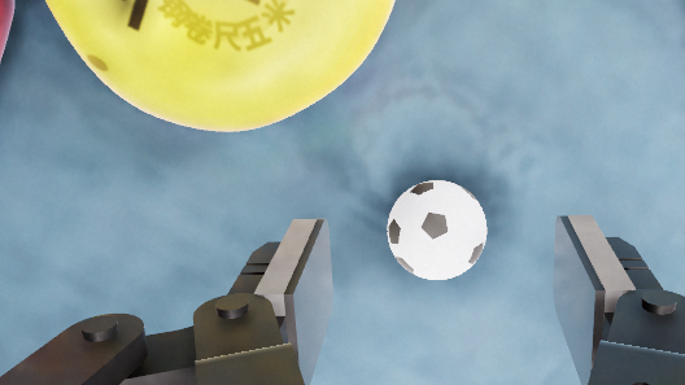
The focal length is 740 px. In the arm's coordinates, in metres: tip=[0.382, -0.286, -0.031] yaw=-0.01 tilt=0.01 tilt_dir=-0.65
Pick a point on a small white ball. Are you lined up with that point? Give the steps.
Small white ball: pixel (423, 235)
Going straight down, the gripper lands at: (441, 253)
Offset right in the image ~ -0.004 m
Offset up in the image ~ 0.004 m
Image right, in the arm's axes = (cos(yaw), sin(yaw)) = (cos(-0.01), sin(-0.01)) = (1.000, -0.010)
Image up, in the arm's axes = (-sin(yaw), cos(yaw)) = (0.010, 1.000)
Move = offset right * image right + offset up * image up = -0.004 * (1.000, -0.010) + 0.004 * (0.010, 1.000) = (-0.004, 0.004) m
New position = tip + move = (0.382, -0.286) + (-0.004, 0.004) = (0.378, -0.282) m
Length of the move = sqrt((-0.004)**2 + 0.004**2) = 0.006 m
Lined up (within 0.02 m)? 0.006 < 0.02, so yes
